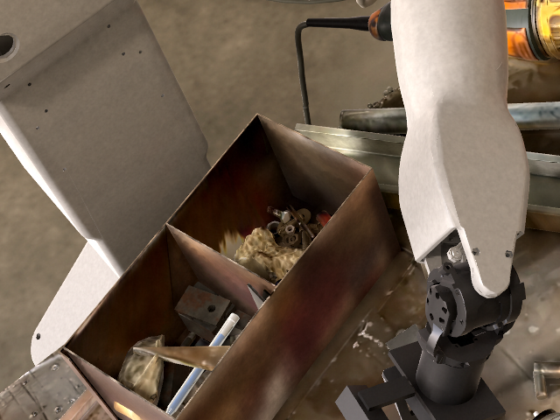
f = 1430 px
What depth would a depth sensor at the camera report for point x=177, y=38 in metres? A rough figure will do.
Answer:
3.1
please estimate depth for the pen at x=184, y=388
Measure in metres. A rough figure will do.
Answer:
1.4
Depth estimate for point x=428, y=178, please. Measure in metres. A rough figure will do.
Answer:
1.2
I'd like the distance from the camera to point x=205, y=368. Measure in metres. A rough figure will do.
Answer:
1.5
Find the depth of point x=240, y=31. Measure in metres. A rough figure will do.
Answer:
3.1
Compute the depth of point x=366, y=367 in camera coordinates. Measure in metres. A rough figure will do.
Answer:
1.5
Tell me the distance from the viewpoint to point x=410, y=143. Measure in metres. A rough figure will do.
Answer:
1.3
